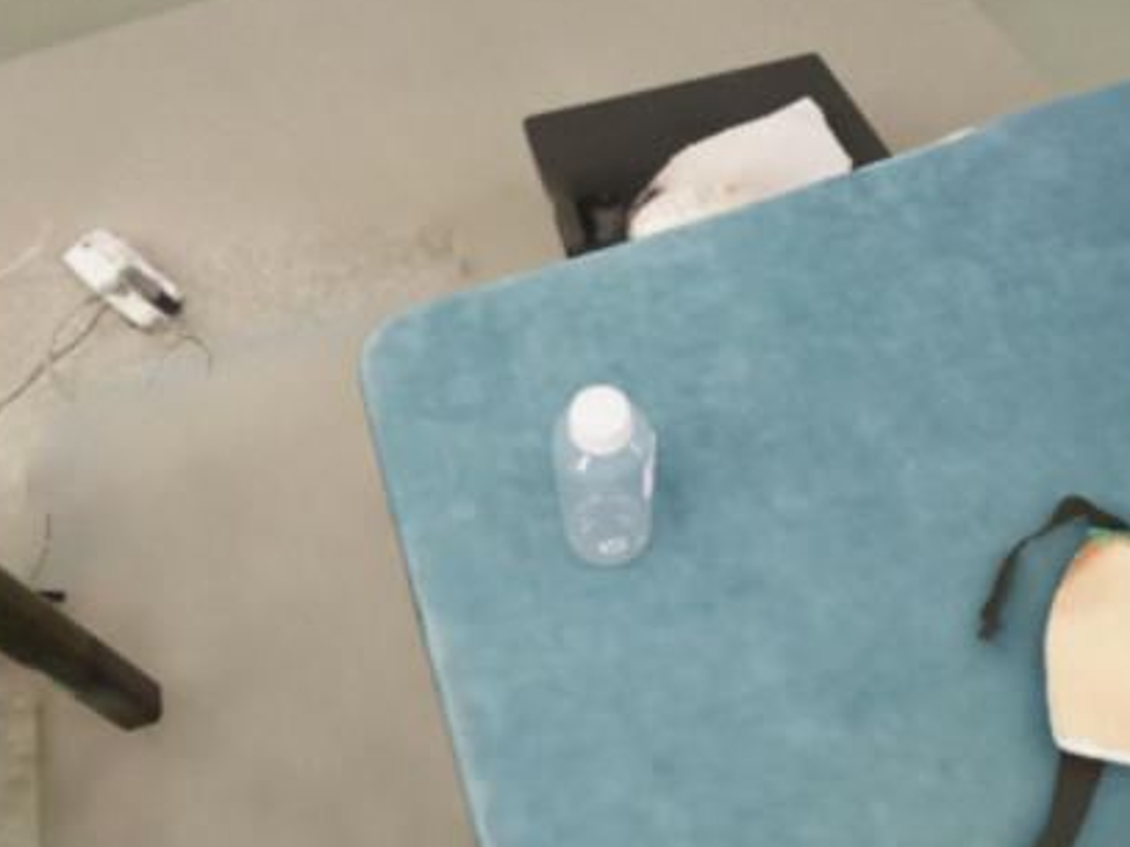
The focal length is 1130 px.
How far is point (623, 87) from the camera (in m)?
2.133
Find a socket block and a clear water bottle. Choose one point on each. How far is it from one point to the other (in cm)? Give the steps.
Socket block: pixel (126, 270), depth ≈ 196.3 cm
Clear water bottle: pixel (587, 490), depth ≈ 64.7 cm
Offset in the image plane ≈ 76.9 cm
Depth offset = 196.3 - 64.7 = 131.6 cm
Total distance = √(offset in the image plane² + depth offset²) = √(76.9² + 131.6²) = 152.4 cm
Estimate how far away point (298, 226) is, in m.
2.019
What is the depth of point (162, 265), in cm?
200.1
